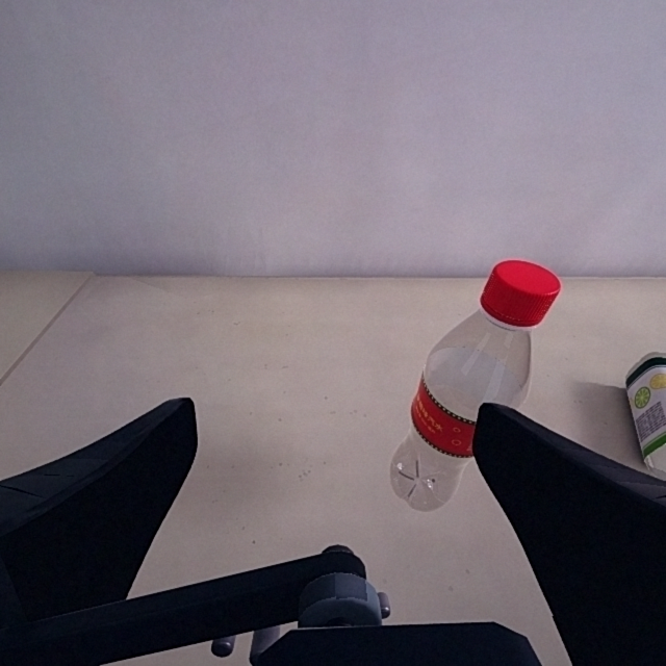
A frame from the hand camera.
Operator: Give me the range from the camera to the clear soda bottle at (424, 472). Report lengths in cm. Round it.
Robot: 25 centimeters.
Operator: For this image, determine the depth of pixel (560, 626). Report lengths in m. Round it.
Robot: 0.08 meters.
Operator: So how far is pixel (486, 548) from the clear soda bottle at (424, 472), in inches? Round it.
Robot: 4 inches.
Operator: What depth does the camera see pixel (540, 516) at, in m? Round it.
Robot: 0.09 meters.
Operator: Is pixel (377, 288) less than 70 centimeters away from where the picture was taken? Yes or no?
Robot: Yes.
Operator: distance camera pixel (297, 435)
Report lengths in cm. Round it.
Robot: 34 centimeters.
